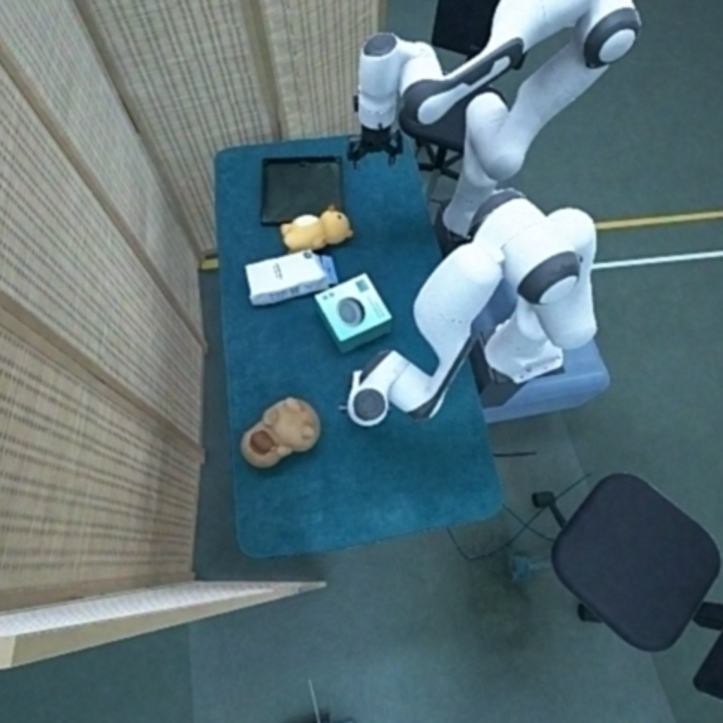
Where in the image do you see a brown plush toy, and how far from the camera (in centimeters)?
(286, 420), 118.6 centimeters

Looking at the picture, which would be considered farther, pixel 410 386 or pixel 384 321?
pixel 384 321

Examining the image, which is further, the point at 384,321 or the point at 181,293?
the point at 181,293

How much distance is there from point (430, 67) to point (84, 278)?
92.7 centimetres

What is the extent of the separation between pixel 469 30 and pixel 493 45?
56.23 inches

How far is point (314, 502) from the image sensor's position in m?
1.228

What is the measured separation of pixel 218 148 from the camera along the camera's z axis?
1.814 m

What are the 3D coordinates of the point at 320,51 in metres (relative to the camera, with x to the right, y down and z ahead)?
(-0.147, -1.088, 1.662)

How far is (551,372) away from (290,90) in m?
1.345

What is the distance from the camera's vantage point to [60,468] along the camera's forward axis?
0.973 m

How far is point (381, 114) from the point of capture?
1096 millimetres

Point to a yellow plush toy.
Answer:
[308,229]

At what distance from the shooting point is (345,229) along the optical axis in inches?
58.71

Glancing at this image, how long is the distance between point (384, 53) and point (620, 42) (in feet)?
1.557

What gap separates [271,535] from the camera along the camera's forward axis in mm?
1192

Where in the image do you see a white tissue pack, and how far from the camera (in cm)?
[303, 268], 142.5 cm

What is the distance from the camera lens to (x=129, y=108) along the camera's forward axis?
1.563 metres

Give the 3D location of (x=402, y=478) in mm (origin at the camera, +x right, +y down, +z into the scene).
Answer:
(109, 318, 1261)

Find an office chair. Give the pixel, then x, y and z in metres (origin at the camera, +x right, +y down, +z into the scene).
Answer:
(619,554), at (0.794, 0.601, 1.472)

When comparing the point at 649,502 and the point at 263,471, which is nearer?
the point at 263,471

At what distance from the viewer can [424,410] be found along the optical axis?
101.0 centimetres
